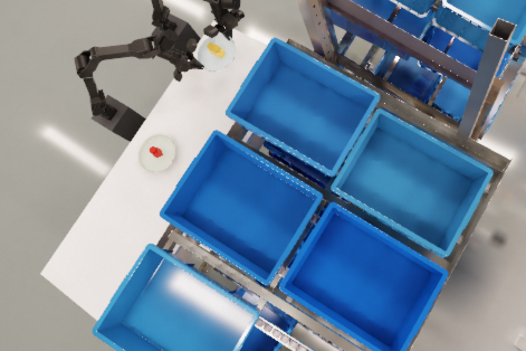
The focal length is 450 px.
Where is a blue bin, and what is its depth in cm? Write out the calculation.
Location: (231, 219)
Endpoints: (185, 171), (296, 241)
Size in the image = √((296 - 185)² + (241 - 171)²) = 131 px
Physical size ≈ 48.3 cm
Distance = focal length · physical size / size in the image = 450 · 48.3 / 131 = 165.9 cm
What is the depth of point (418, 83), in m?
2.455
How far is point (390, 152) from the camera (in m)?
1.783
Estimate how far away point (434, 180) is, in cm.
175.3
